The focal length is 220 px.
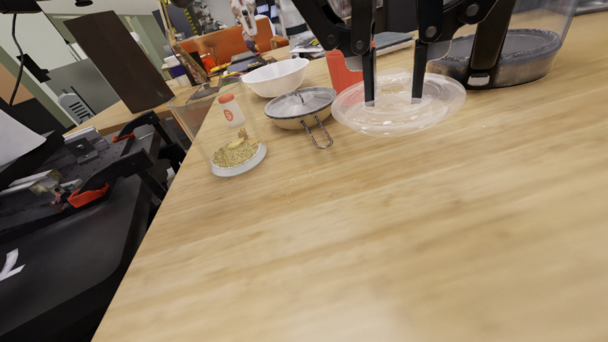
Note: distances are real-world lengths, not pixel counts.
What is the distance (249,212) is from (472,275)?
0.180m

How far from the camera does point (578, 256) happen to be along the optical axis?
0.127m

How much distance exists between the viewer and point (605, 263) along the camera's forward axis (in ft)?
0.397

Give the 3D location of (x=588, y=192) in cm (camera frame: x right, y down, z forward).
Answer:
(20.4, 1.5, 15.5)

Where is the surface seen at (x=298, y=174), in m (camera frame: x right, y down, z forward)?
(-0.006, 0.004, 0.247)

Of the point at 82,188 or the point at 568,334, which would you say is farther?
the point at 82,188

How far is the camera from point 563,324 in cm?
10.6

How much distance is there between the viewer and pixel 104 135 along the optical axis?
0.967 meters

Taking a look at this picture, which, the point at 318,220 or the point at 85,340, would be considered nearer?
the point at 318,220

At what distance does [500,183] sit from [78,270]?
38.5cm

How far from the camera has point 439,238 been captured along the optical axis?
0.502ft

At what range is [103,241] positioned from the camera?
0.230 metres

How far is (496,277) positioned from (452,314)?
0.121 ft

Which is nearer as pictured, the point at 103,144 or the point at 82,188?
the point at 82,188

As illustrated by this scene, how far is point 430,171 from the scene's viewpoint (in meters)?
0.205

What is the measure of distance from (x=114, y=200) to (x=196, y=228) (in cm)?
17.1

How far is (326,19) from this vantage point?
0.135 meters
